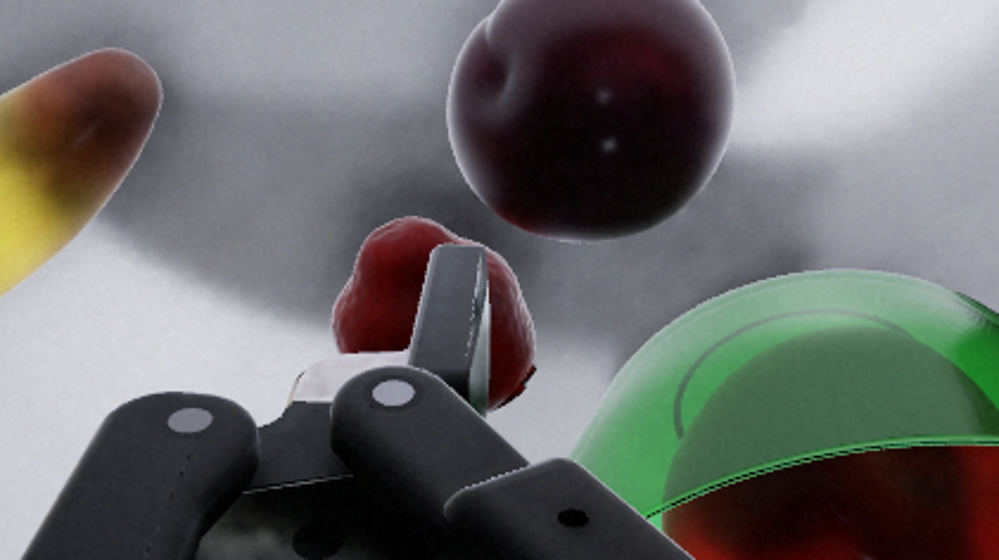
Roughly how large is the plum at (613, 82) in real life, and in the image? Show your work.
True size ≈ 5.2 cm
Opposite edges: (488, 207), (696, 0)
Apparent size = √((696 - 488)² + (207 - 0)²) = 293 px
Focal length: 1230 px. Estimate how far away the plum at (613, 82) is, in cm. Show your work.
Distance = focal length × true size / apparent size = 1230 × 5.2 / 293 = 21.8 cm
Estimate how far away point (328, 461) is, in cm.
11.8
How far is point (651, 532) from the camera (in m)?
0.095
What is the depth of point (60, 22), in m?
0.245
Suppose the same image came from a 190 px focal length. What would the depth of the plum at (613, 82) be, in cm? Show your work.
Distance = focal length × true size / apparent size = 190 × 5.2 / 293 = 3.4 cm
